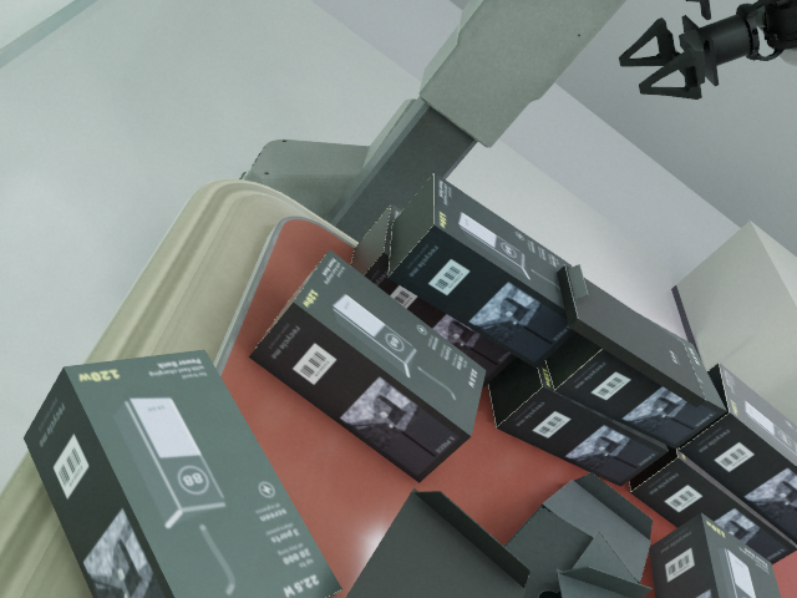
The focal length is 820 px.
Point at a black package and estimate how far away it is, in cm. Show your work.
Pixel: (387, 349)
Edges: (287, 302), (469, 438)
Size in the image = √((469 − 287)² + (438 − 302)²) = 227 px
Physical size ≈ 18.1 cm
Distance from the camera = focal length × physical size / size in the image = 820 × 18.1 / 227 = 65.4 cm
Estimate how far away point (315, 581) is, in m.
0.462
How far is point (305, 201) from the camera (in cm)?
178.3
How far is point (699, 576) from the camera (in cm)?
75.8
